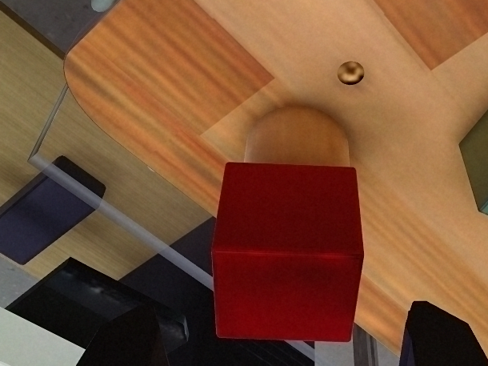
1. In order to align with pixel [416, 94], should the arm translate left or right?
right
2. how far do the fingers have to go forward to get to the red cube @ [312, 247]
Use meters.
0.011
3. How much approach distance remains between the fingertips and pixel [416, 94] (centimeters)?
6.7
